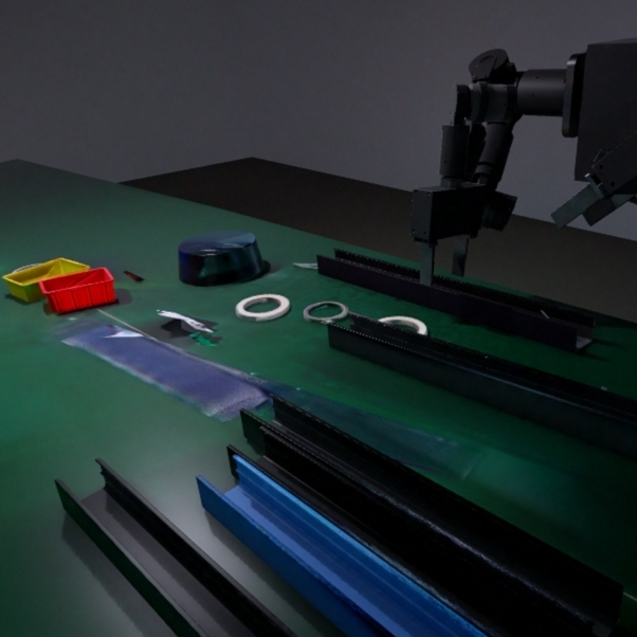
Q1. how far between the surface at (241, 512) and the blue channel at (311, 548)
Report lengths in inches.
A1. 3.3 inches

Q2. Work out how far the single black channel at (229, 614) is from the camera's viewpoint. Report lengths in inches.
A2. 23.5 inches

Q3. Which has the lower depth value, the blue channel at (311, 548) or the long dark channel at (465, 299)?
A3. the blue channel

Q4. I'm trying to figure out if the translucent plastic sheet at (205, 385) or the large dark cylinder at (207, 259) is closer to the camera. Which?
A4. the translucent plastic sheet

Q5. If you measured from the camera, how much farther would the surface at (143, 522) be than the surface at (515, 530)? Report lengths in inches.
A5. 4.7 inches

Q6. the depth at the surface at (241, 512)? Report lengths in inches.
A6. 26.0 inches

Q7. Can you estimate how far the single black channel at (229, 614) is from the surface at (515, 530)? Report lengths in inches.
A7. 11.3 inches

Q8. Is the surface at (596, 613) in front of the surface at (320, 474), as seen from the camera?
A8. yes

